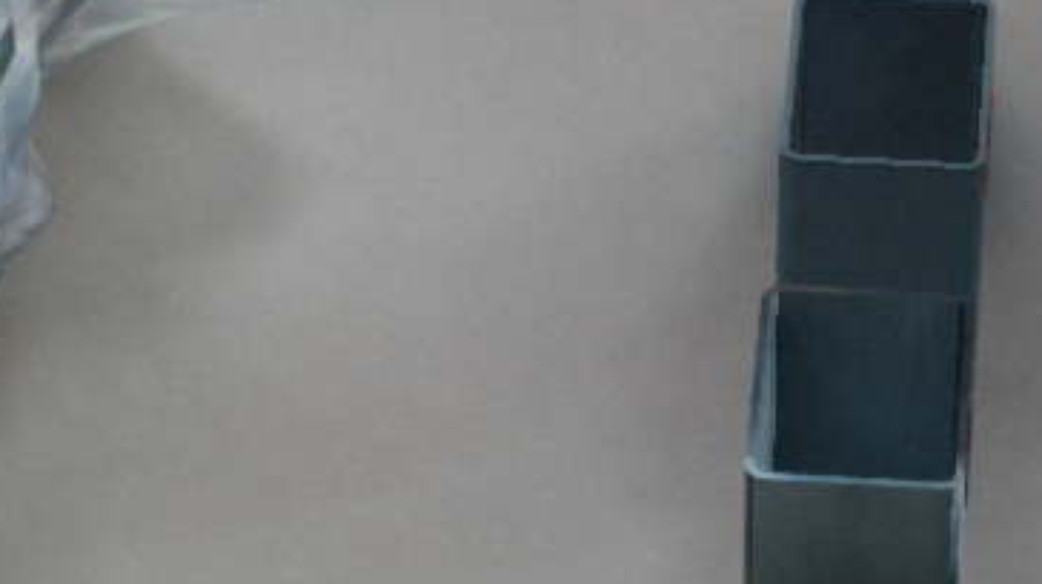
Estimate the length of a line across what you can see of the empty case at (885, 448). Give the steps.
True size ≈ 3.0 cm
Edge pixels: (747, 441), (967, 453)
Apparent size = √((967 − 747)² + (453 − 441)²) = 220 px
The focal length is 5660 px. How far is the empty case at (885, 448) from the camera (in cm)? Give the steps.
Distance = focal length × true size / apparent size = 5660 × 3.0 / 220 = 77.2 cm
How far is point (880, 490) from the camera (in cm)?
76.7
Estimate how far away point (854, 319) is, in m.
0.798
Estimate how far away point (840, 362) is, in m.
0.804
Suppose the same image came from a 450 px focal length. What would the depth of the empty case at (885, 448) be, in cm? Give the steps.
Distance = focal length × true size / apparent size = 450 × 3.0 / 220 = 6.1 cm
